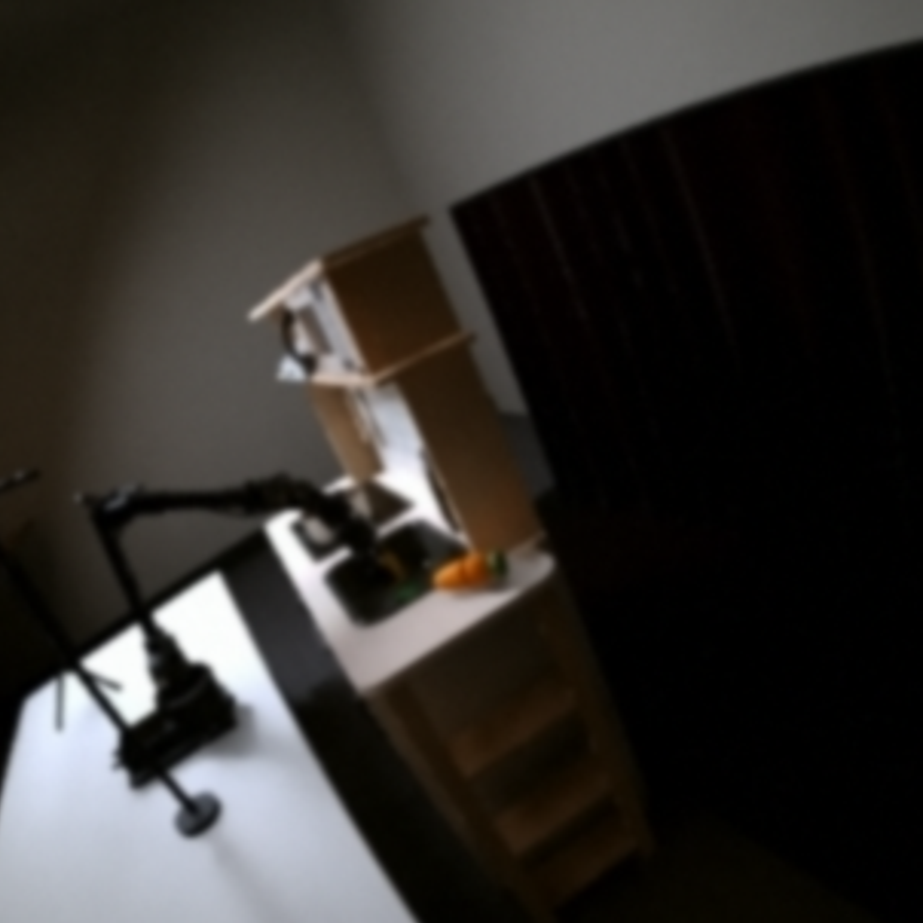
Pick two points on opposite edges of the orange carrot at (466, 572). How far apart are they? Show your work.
True span ~ 8.9 cm
Edge pixels: (434, 581), (507, 563)
Span in pixels = sqrt((507 - 434)**2 + (581 - 563)**2) = 75 px
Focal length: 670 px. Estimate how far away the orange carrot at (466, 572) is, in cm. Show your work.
Depth = focal length * true span / span in pixels = 670 * 8.9 / 75 = 79.5 cm
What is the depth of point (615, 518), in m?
2.02
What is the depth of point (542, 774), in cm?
95.1
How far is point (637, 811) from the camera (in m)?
0.95
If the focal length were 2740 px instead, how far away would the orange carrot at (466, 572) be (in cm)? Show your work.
Depth = focal length * true span / span in pixels = 2740 * 8.9 / 75 = 325.1 cm
